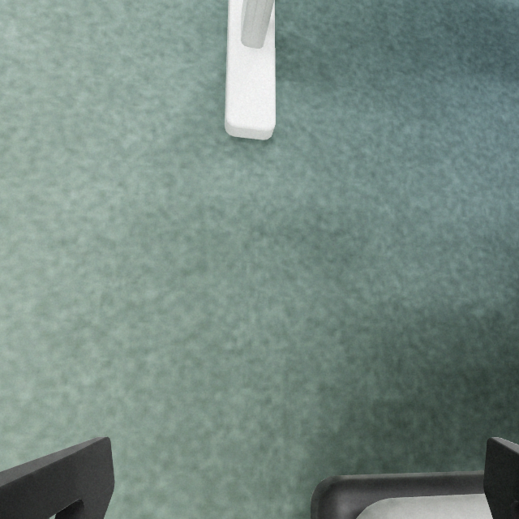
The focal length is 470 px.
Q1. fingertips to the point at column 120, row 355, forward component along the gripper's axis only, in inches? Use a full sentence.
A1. Projected onto the approach axis, the distance from the fingertips to the point at column 120, row 355 comes to 13.4 in.

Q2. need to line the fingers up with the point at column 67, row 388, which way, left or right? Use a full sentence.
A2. Relative to my fingers, the point at column 67, row 388 is on my left.

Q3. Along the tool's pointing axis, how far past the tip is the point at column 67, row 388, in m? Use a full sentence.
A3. Counting only the direction the gripper points, the point at column 67, row 388 is ahead of the jaw tips by 0.315 m.

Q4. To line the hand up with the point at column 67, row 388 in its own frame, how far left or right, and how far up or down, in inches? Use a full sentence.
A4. To center the point at column 67, row 388 on the tool axis, the gripper moves 9.1 in left and 5.8 in down.

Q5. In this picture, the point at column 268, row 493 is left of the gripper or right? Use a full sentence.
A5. With the gripper as reference, the point at column 268, row 493 sits to the left.

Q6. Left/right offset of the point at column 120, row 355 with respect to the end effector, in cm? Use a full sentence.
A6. I need to move sideways to line up with the point at column 120, row 355, and the move is 18.9 cm left.

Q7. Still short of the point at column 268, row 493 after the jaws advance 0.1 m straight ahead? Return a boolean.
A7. True

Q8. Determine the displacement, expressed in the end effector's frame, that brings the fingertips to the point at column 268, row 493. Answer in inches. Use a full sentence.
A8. Measured from the fingertips in the gripper's own frame, the point at column 268, row 493 lies 1.6 in left, 10.2 in down and 12.2 in forward.

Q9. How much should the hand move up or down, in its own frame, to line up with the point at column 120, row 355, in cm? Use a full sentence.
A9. The up/down move of the end effector in its own frame that lines it up with the point at column 120, row 355 is 12.4 cm down.

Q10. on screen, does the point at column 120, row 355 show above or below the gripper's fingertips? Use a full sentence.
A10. The point at column 120, row 355 appears above the gripper's fingertips in the image.

